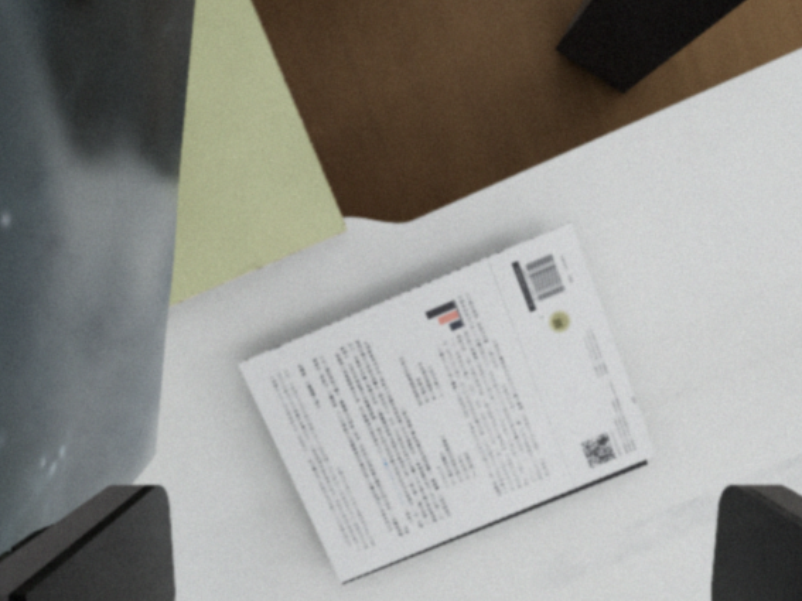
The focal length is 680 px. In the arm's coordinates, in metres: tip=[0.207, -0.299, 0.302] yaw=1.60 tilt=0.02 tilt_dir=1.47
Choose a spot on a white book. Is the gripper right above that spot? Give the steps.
White book: pixel (525, 420)
Spot straight below the gripper: (400, 330)
Offset right in the image ≈ 0.091 m
Offset up in the image ≈ -0.066 m
Image right, in the arm's axes = (cos(yaw), sin(yaw)) = (cos(1.60), sin(1.60)) = (-0.029, 1.000)
Image up, in the arm's axes = (-sin(yaw), cos(yaw)) = (-1.000, -0.029)
Move = offset right × image right + offset up × image up = 0.091 × (-0.029, 1.000) + (-0.066) × (-1.000, -0.029) = (0.063, 0.093) m
Goal = tip + move = (0.207, -0.299) + (0.063, 0.093) = (0.270, -0.206) m
Distance to move = √(0.063² + 0.093²) = 0.112 m
Lined up (within 0.02 m)? 0.112 ≥ 0.02, so no
